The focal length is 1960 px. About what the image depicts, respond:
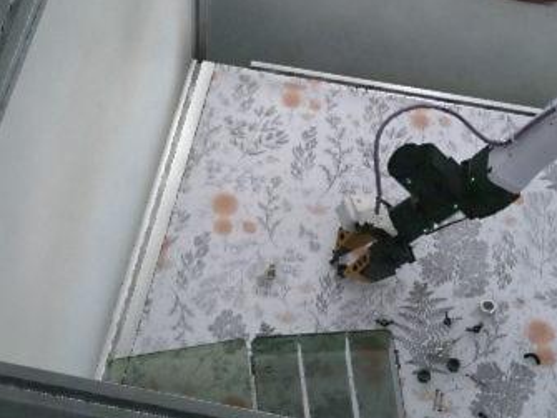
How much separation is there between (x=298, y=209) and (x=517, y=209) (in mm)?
324

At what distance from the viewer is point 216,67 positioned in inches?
119.58

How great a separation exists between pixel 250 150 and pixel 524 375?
0.54m

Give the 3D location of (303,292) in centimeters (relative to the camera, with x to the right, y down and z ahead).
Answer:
(3.6, 11.8, 279.3)

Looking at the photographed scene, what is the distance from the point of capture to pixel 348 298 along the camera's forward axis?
278.9 centimetres

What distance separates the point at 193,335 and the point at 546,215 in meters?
0.56

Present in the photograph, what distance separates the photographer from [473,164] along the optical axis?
269.0cm

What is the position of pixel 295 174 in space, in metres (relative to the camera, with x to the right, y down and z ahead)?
(0.025, -0.052, 2.918)

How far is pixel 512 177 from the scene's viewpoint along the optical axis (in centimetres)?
263.0

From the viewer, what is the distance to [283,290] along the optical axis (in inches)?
109.98

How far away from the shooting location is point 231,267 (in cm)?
281.4

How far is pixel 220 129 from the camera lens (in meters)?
2.96

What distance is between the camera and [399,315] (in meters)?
2.77

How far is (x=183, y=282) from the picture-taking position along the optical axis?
110.09 inches

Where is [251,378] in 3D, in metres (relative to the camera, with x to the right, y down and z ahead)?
(-0.037, 0.234, 2.705)
